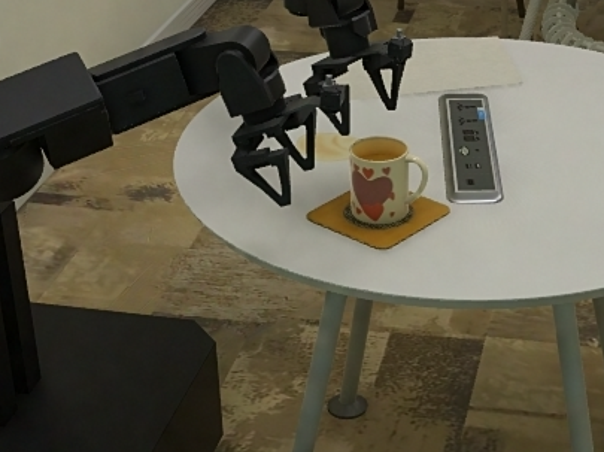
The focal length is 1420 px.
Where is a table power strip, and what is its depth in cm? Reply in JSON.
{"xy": [480, 164], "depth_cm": 211.2}
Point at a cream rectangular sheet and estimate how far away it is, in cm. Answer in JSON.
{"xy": [476, 49], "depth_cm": 252.1}
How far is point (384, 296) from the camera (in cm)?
180.5
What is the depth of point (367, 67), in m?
1.933
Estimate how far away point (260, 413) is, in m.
2.783
